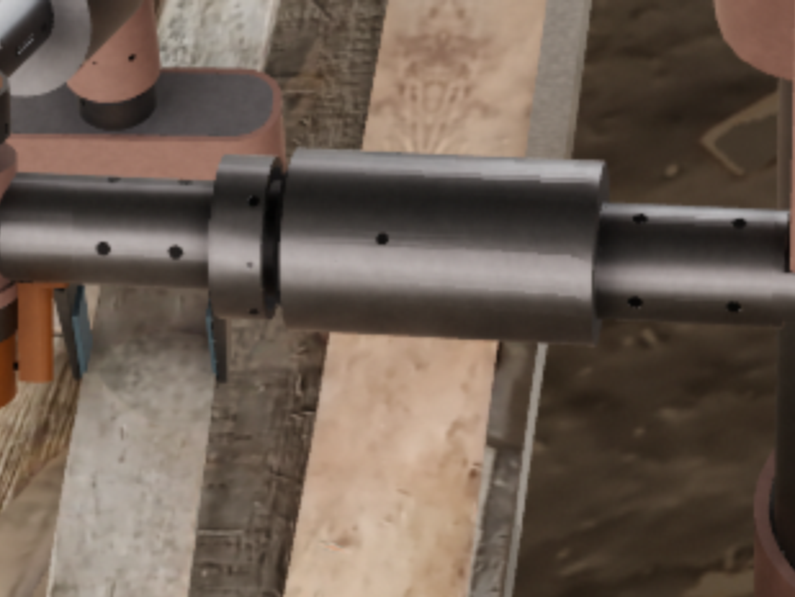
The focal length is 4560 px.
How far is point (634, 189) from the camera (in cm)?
363.3
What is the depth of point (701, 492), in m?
3.388
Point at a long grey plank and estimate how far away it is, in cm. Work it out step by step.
Location: (127, 492)
Edge pixels: (64, 480), (200, 496)
Span in the image = √((200 - 64)² + (496 - 480)²) = 137 px
Real span ≈ 6.5 cm
Depth = focal length · real span / span in the image = 4560 · 6.5 / 137 = 216.4 cm
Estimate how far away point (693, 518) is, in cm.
337.0
